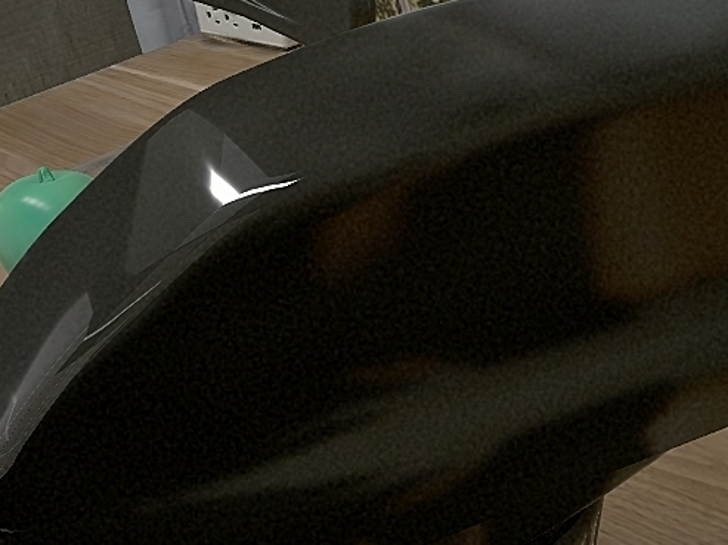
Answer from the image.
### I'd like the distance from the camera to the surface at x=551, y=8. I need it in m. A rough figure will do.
0.07 metres.

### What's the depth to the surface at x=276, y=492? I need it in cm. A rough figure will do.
7 centimetres.

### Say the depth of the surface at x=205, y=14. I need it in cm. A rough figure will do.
106 centimetres.

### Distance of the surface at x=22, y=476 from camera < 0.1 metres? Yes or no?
Yes.

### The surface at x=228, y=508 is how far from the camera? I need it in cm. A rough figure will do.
7 centimetres.

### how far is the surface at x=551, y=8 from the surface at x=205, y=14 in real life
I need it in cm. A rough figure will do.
103 centimetres.

